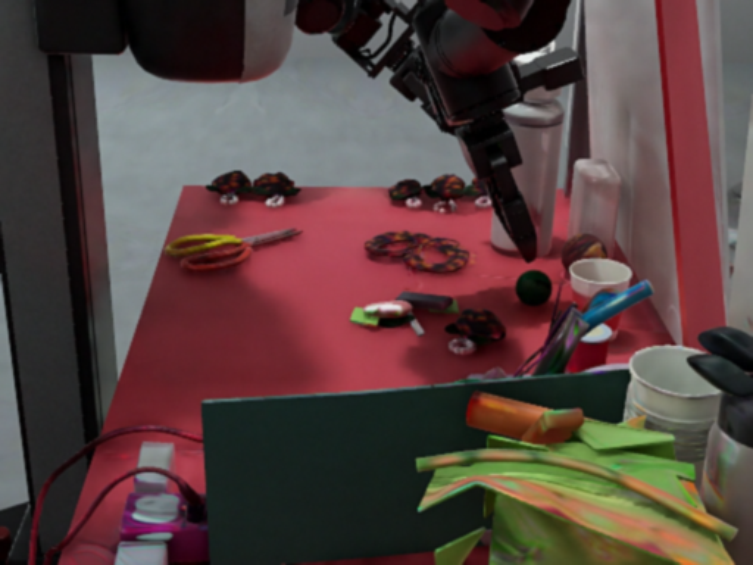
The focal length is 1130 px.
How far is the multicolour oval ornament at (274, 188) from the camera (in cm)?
172.8
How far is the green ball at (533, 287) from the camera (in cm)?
137.4
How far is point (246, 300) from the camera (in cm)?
138.0
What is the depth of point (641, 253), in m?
1.439
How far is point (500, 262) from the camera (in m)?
1.505
